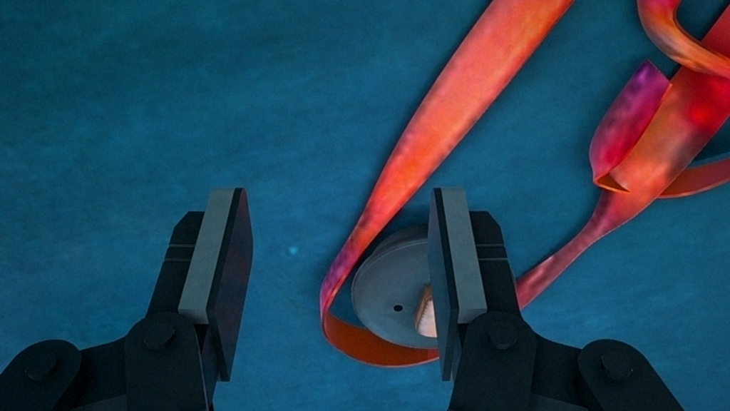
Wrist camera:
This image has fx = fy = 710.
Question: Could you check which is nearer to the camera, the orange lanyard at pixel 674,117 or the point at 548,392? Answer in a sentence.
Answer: In this photo, of the orange lanyard at pixel 674,117 and the point at 548,392, the one closer to the camera is the point at 548,392.

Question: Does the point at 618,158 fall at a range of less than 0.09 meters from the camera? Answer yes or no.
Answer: no

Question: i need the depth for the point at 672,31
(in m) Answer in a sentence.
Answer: The camera sees the point at 672,31 at a depth of 0.196 meters.

